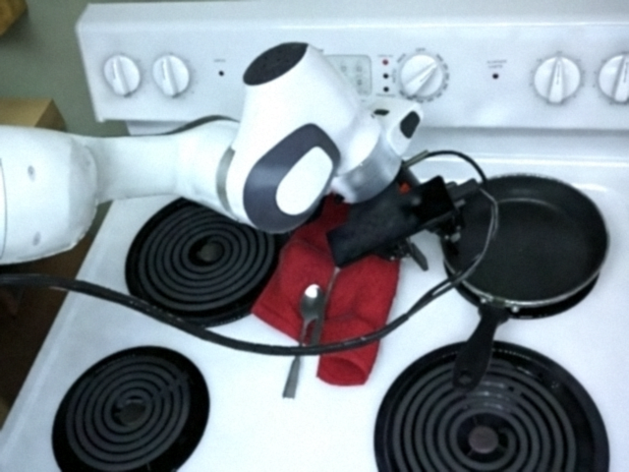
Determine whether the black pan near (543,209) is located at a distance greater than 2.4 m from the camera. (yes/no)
No
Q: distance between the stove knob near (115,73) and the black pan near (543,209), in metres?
0.596 m
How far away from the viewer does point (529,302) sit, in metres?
0.859 m
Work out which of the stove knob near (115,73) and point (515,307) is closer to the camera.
Point (515,307)
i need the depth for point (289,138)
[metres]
0.693 m
